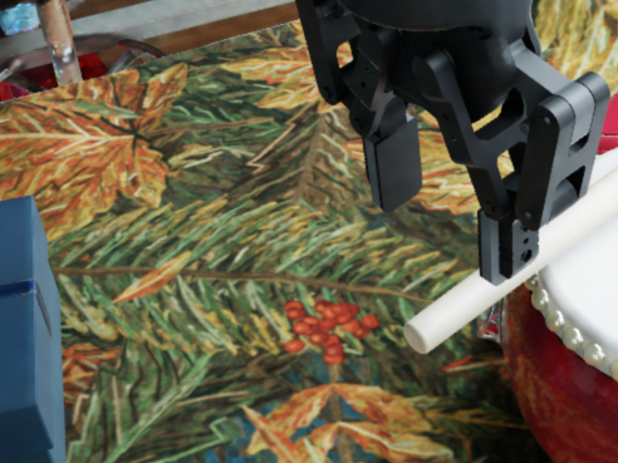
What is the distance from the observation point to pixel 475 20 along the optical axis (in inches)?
18.01

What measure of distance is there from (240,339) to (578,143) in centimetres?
32.5

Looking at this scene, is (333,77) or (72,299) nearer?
(333,77)

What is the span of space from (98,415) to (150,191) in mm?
174

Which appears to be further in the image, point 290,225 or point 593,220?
point 290,225

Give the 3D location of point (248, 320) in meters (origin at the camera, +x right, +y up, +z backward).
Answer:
(-0.033, -0.048, -0.775)

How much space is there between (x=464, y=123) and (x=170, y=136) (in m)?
0.429

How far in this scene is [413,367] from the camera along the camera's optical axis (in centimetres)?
73.7

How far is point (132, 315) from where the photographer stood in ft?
2.587

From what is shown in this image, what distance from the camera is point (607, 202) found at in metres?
0.625

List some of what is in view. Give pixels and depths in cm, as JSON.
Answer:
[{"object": "wooden drum stick", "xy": [479, 289], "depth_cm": 59.4}]

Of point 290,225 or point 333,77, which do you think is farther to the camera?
point 290,225

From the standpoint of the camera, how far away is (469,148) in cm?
49.6

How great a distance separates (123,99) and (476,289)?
40.6cm

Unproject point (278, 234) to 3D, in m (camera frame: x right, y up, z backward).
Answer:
(-0.018, -0.001, -0.821)

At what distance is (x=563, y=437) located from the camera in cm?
62.2

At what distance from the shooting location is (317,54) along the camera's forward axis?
1.816 feet

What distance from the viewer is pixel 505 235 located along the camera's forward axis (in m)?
0.525
